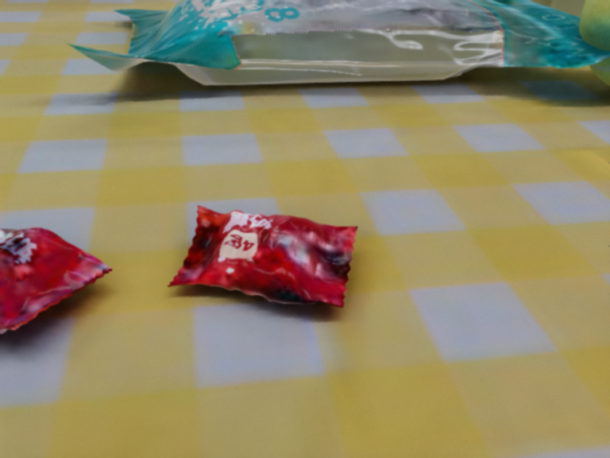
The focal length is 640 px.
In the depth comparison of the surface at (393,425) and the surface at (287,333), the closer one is the surface at (393,425).
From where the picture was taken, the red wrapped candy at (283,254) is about 6.1in away.
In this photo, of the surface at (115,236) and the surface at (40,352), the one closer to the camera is the surface at (40,352).
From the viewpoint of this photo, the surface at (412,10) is 11.8in away.
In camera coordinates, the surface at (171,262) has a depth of 6.8in.
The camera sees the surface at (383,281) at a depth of 6.6in.
